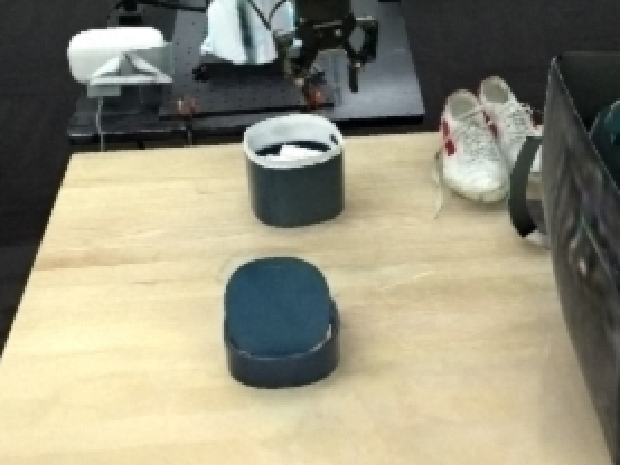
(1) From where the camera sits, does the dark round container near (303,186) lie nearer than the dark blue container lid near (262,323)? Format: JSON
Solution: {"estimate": false}
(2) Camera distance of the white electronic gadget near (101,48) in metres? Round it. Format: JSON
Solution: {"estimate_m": 1.9}
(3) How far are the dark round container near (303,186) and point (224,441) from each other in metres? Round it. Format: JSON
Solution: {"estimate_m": 0.4}
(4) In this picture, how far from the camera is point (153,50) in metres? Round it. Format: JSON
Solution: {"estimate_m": 1.8}
